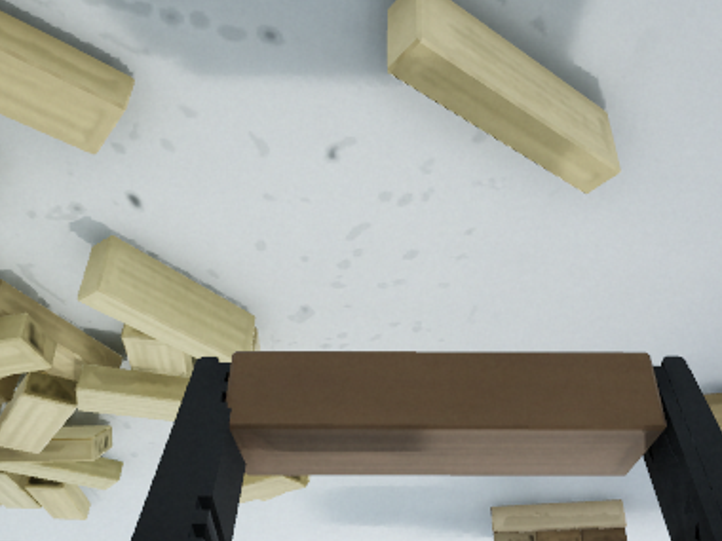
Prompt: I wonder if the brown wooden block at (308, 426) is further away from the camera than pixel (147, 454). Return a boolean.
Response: false

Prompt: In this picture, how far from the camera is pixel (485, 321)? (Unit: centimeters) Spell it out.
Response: twenty-two centimetres

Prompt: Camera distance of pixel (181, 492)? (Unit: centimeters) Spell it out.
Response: ten centimetres

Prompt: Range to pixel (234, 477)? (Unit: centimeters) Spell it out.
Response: eleven centimetres

